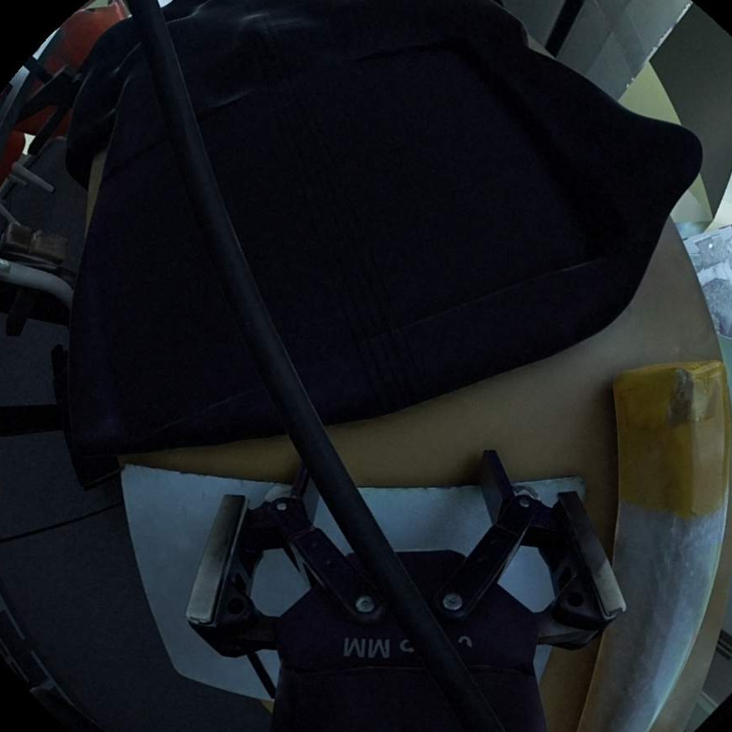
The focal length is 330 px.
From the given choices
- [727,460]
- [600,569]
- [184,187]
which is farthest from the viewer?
[727,460]

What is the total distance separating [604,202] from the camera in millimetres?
134

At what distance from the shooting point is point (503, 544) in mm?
94

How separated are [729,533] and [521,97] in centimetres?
40.9

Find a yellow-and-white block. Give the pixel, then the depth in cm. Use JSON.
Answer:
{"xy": [666, 493], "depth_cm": 10.5}

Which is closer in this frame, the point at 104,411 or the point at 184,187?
the point at 184,187

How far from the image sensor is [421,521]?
0.529 ft

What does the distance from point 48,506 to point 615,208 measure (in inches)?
77.19

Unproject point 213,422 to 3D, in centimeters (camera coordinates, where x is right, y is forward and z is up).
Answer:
(-7.7, 15.3, -2.8)

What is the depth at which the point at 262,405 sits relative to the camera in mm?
151

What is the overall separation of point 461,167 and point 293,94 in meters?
0.127

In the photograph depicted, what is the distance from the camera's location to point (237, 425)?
0.503 feet

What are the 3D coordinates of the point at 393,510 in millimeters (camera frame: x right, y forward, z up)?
(14, 163, -76)

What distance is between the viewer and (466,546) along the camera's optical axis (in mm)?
158

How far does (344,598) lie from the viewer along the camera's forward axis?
80 millimetres

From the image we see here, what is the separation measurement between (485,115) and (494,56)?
65mm

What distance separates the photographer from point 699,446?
9.8cm

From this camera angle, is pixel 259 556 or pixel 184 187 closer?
pixel 184 187
